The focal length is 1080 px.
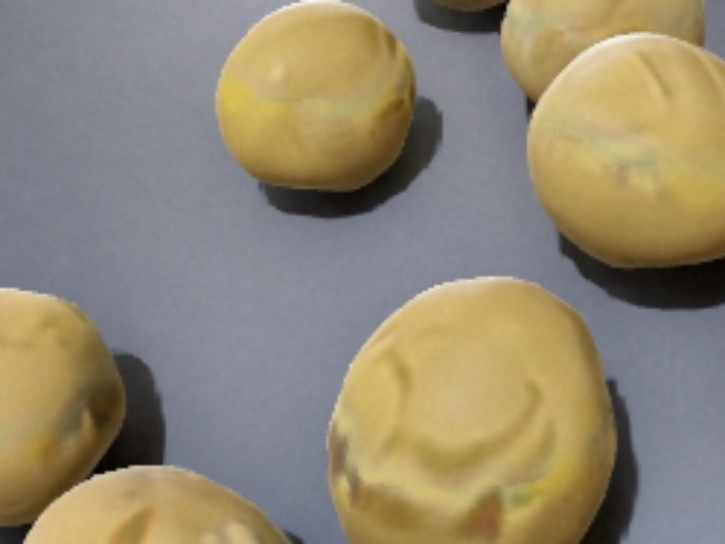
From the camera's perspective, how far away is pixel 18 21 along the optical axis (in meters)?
0.255

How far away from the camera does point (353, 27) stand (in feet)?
0.590

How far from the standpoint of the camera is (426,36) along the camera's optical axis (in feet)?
0.713

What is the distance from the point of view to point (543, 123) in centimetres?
15.5

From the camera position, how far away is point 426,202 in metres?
0.189

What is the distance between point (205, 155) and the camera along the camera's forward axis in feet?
0.693

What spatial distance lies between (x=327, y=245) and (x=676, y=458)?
7.1 cm

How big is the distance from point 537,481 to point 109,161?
124 mm

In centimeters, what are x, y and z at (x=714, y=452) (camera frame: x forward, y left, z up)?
(14.7, -4.9, -2.5)

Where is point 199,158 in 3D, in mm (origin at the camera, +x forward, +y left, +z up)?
(211, 30, 22)

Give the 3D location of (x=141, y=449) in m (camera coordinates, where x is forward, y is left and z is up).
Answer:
(0.173, 0.033, -0.027)

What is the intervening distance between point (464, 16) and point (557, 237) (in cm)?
6.3

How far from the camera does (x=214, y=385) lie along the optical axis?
0.580ft

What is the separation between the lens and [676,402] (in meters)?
0.153

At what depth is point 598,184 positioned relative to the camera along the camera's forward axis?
14.4cm
